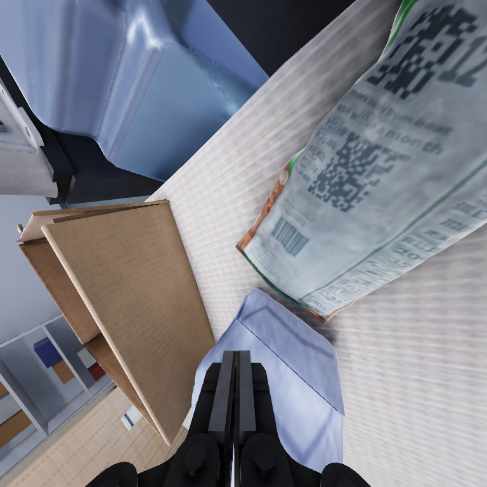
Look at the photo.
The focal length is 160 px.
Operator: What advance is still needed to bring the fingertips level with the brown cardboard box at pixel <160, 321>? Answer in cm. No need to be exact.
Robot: approximately 10cm
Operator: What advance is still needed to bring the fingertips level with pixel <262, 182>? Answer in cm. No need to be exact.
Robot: approximately 5cm
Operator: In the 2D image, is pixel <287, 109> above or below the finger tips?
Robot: above
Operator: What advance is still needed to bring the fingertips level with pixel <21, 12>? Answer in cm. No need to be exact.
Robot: approximately 10cm
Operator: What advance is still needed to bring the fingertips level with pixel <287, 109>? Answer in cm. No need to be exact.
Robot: approximately 3cm
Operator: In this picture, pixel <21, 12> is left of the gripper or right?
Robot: left
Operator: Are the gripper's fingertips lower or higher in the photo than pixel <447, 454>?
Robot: higher
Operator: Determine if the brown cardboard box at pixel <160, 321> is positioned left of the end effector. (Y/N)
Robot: Y
